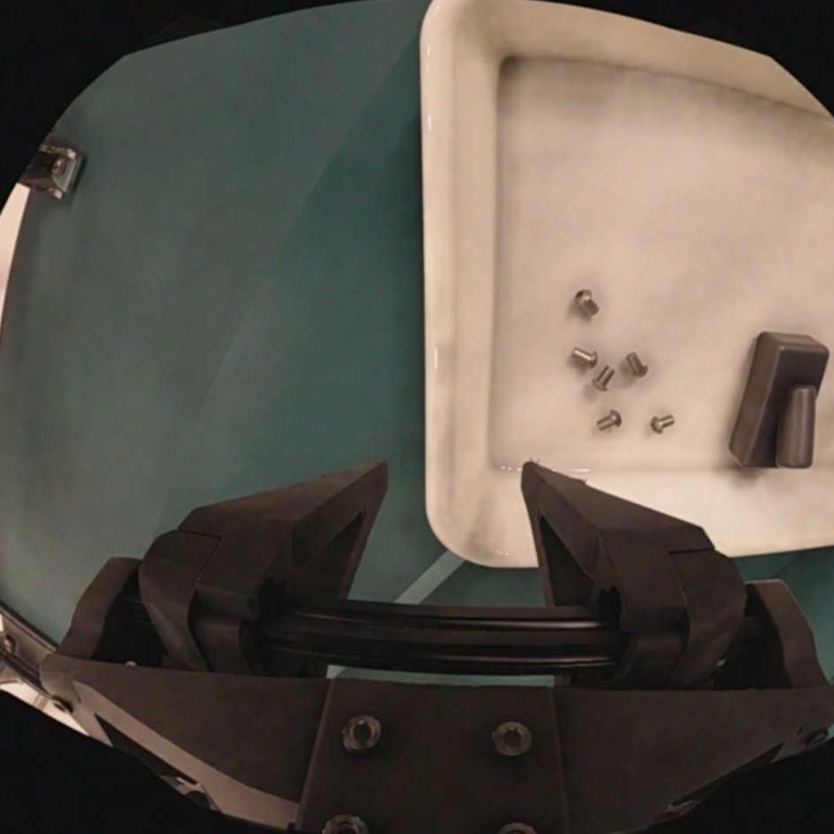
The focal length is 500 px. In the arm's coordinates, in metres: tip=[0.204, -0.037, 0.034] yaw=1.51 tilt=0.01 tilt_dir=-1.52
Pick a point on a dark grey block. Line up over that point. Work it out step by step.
Dark grey block: pixel (787, 424)
Spot straight below the gripper: (455, 453)
Error right in the image ≈ 0.144 m
Error up in the image ≈ 0.011 m
Image right, in the arm's axes = (cos(yaw), sin(yaw)) = (cos(1.51), sin(1.51)) = (0.061, 0.998)
Image up, in the arm's axes = (-sin(yaw), cos(yaw)) = (-0.998, 0.061)
Move = error right * image right + error up * image up = 0.144 * (0.061, 0.998) + 0.011 * (-0.998, 0.061) = (-0.002, 0.144) m
Target = tip + move = (0.204, -0.037) + (-0.002, 0.144) = (0.202, 0.107) m
Length of the move = sqrt((-0.002)^2 + 0.144^2) = 0.144 m
Lined up before the move (within 0.02 m)? 0.144 >= 0.02, so no
